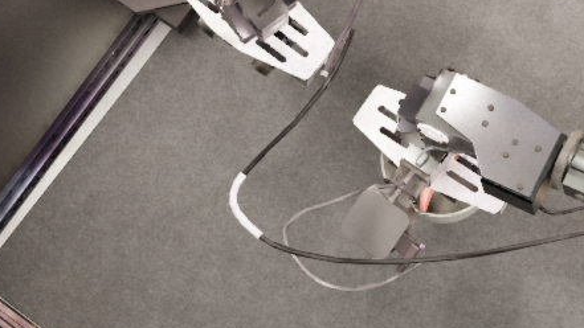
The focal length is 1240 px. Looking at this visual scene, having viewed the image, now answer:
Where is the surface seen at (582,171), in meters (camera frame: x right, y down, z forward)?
(0.209, 0.005, 0.888)

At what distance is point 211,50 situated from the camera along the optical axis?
129.5 cm

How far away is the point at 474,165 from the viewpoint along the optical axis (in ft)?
3.51

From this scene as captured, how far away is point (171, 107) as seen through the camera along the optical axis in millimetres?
1286

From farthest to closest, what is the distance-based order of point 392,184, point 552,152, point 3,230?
point 3,230, point 392,184, point 552,152

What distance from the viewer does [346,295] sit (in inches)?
47.94

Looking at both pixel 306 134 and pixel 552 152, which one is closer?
pixel 552 152

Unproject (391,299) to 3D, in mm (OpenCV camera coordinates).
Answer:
(97, 133, 1211)

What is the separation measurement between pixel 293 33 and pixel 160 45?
1.008ft

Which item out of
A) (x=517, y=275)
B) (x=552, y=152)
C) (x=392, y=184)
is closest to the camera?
(x=552, y=152)

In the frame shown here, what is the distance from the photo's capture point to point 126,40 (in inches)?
51.04

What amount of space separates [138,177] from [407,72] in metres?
0.30

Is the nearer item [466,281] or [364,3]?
[466,281]

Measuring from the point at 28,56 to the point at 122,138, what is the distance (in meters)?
0.14

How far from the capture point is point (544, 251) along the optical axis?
1203mm

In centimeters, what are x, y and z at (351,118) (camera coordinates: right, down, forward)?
(6.1, -4.7, 125.9)

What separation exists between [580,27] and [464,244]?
0.25 m

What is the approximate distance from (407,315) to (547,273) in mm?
142

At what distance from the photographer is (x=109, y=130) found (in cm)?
128.9

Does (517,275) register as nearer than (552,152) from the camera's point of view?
No

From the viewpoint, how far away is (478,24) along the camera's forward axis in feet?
4.15

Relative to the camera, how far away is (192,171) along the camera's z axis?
1.27 m

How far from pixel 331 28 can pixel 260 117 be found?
11.9cm
